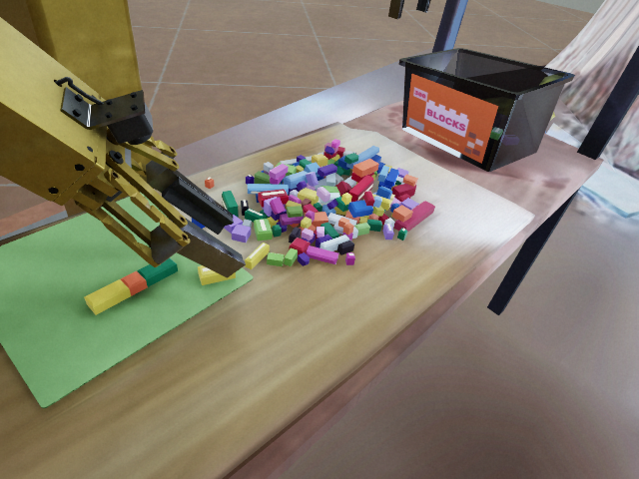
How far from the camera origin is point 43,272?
39.6 centimetres

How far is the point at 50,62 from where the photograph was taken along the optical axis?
273 mm

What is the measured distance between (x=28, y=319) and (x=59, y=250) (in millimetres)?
85

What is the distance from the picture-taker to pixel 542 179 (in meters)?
0.648

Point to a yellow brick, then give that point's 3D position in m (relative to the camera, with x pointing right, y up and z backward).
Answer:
[257,252], at (-0.062, -0.013, -0.431)

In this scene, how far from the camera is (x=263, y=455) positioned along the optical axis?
0.302 m

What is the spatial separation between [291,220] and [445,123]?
1.086 feet

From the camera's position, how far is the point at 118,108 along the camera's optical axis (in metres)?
0.272

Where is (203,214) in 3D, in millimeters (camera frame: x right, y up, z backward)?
(-104, 23, -386)

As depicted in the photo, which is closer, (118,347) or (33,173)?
(33,173)

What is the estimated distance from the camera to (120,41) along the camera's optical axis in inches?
29.58

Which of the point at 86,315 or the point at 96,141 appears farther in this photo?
the point at 86,315

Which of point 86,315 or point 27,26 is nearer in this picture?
point 86,315

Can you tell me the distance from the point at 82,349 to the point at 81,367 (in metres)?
0.017

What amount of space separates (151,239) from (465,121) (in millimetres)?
497

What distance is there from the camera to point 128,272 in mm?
406

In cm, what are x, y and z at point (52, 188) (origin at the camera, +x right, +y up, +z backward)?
(-15.7, 3.0, -25.4)

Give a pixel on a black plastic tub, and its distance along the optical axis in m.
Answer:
(494,115), 0.595 m

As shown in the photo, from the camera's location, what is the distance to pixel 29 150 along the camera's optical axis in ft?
0.767
